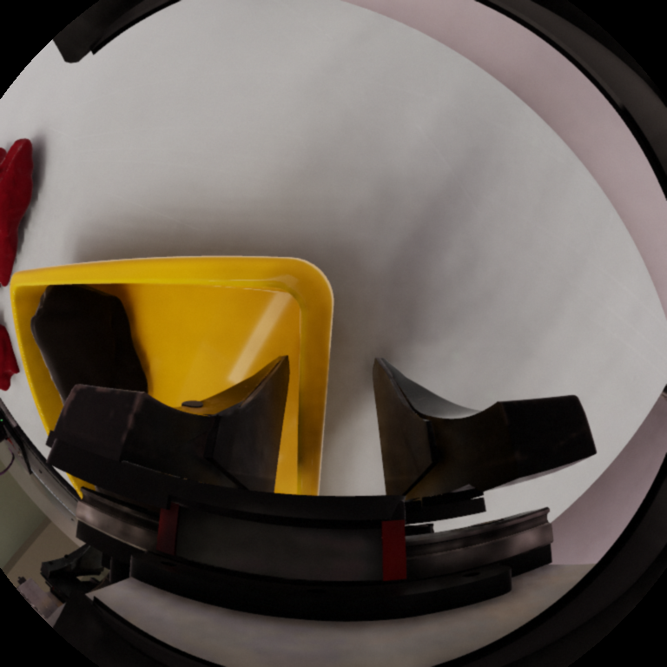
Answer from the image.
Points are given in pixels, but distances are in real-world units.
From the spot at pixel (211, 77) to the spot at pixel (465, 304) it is 23.2 cm.
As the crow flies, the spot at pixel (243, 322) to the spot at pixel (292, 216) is 7.1 cm.
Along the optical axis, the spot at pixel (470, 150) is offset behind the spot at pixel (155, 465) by 9.3 cm.
